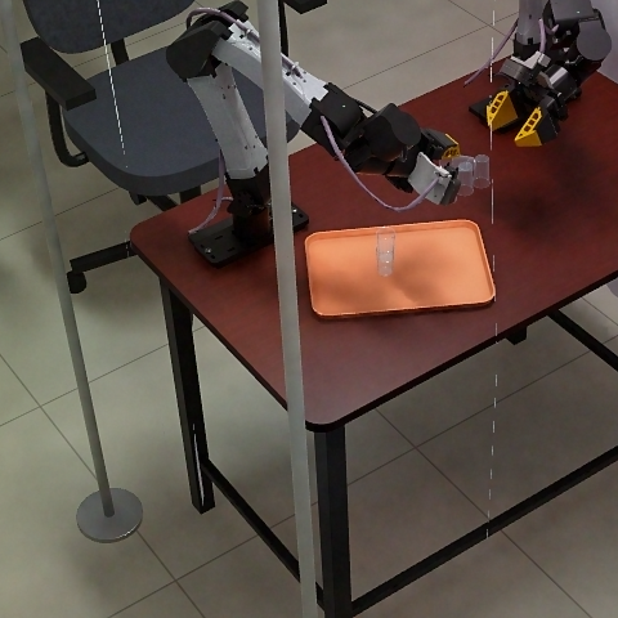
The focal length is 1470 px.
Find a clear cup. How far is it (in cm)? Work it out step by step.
Location: (383, 249)
Edge pixels: (385, 241), (385, 276)
Size in pixels = 276 - 241 = 35 px
Real size ≈ 5.9 cm
Depth = focal length · real size / size in pixels = 1470 · 5.9 / 35 = 247.8 cm
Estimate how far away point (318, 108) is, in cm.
222.8
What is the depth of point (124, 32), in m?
3.394
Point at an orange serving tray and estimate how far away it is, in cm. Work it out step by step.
Location: (341, 269)
Edge pixels: (309, 277), (487, 261)
Size in pixels = √((487 - 309)² + (277 - 261)²) = 179 px
Real size ≈ 29.7 cm
Depth = focal length · real size / size in pixels = 1470 · 29.7 / 179 = 243.9 cm
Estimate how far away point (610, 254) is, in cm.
243.7
